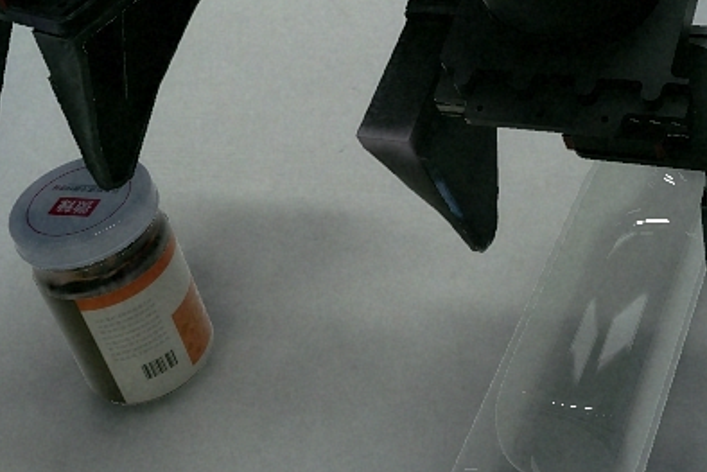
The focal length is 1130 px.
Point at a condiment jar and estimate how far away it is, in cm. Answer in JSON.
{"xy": [122, 313], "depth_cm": 47.4}
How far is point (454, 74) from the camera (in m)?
0.354
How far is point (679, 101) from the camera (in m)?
0.328
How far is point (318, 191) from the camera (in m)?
0.608
